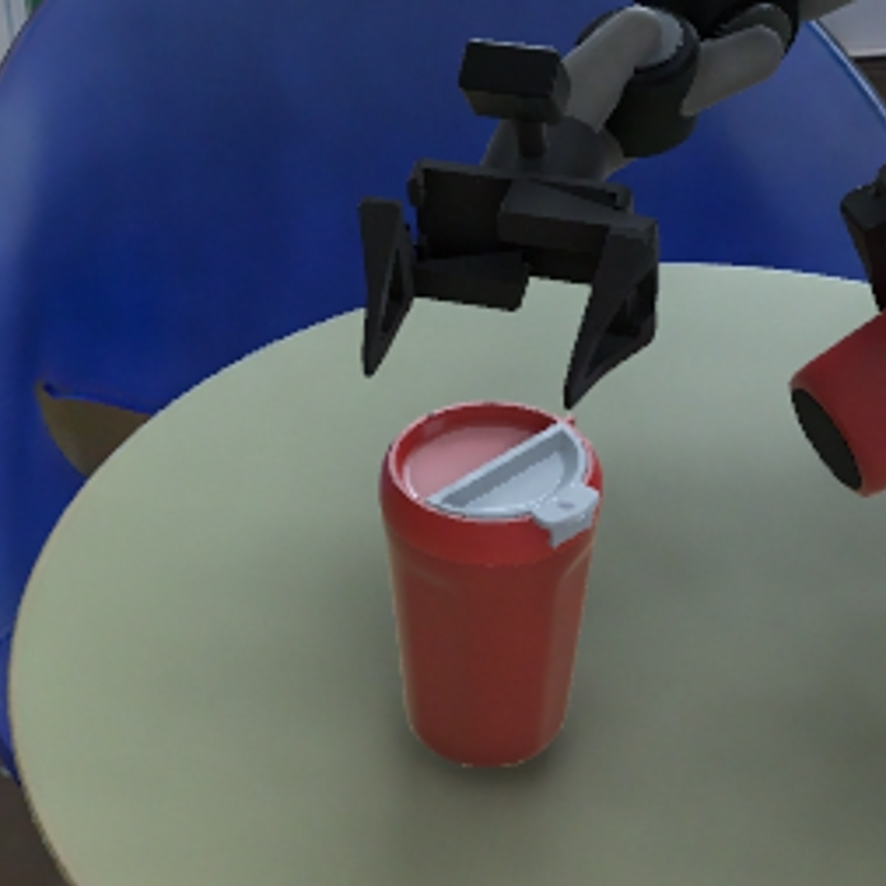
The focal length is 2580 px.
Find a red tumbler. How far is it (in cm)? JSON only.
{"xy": [467, 635], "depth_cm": 102.1}
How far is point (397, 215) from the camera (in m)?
1.17
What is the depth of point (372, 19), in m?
1.62
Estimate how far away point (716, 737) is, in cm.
108.2
